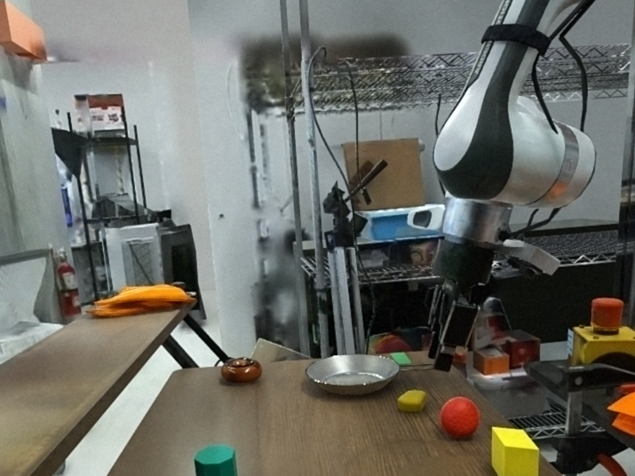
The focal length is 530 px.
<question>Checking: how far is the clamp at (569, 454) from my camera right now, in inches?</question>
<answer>24.9 inches.</answer>
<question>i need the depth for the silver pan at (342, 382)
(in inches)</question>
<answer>29.9 inches.</answer>
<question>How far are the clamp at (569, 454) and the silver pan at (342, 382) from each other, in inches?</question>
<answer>12.0 inches.</answer>
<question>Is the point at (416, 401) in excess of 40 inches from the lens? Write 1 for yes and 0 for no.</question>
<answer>0</answer>
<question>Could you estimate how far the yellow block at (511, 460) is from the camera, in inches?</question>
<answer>18.2 inches.</answer>
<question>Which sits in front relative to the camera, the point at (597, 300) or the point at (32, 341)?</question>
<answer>The point at (597, 300).</answer>
